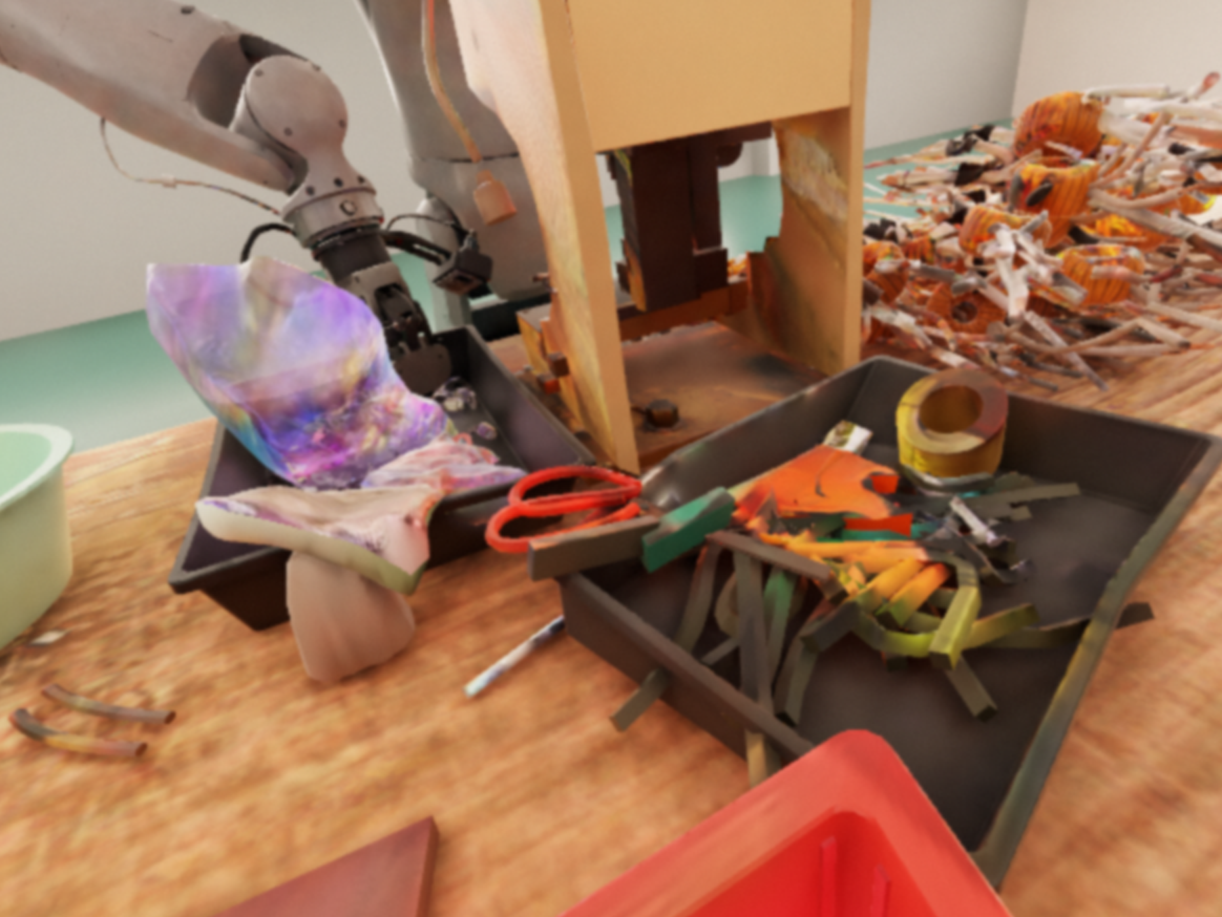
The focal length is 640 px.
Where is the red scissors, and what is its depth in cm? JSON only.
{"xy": [501, 545], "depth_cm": 34.2}
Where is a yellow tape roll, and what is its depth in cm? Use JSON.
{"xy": [963, 426], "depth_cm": 45.5}
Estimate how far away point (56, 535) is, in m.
0.439
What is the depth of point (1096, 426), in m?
0.411
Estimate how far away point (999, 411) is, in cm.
40.5
